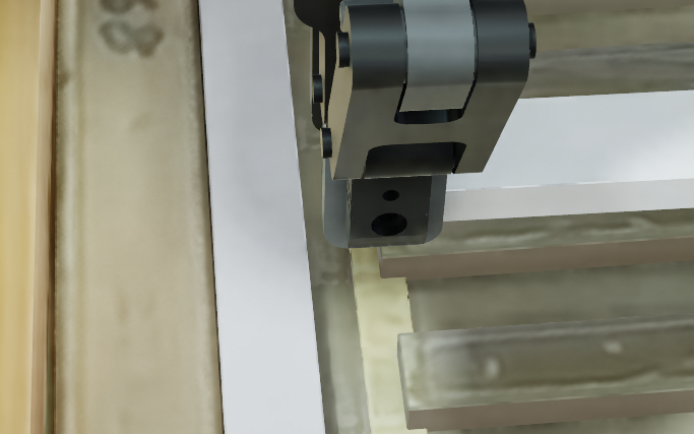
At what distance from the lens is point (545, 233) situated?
499 mm

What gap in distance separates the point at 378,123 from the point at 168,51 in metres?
0.26

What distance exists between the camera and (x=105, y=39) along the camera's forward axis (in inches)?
21.29

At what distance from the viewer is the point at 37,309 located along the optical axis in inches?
18.12

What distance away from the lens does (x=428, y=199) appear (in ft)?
1.15

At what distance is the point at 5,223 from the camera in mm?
464

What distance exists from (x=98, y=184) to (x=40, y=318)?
0.05 m

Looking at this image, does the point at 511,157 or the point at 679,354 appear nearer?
the point at 511,157

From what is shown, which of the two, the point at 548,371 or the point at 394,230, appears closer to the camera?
the point at 394,230

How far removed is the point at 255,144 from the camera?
512mm

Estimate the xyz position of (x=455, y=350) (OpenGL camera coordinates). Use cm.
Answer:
(2.6, -3.2, -47.5)

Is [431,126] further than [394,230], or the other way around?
[394,230]

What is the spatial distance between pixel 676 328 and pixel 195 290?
11.7 centimetres

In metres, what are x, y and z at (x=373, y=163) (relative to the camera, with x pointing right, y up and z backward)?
(0.004, 0.009, -0.313)

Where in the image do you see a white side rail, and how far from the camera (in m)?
(245, 26), 0.540 m

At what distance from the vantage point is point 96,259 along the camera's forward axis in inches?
19.32

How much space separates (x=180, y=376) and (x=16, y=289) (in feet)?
0.15

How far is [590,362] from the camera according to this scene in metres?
0.47
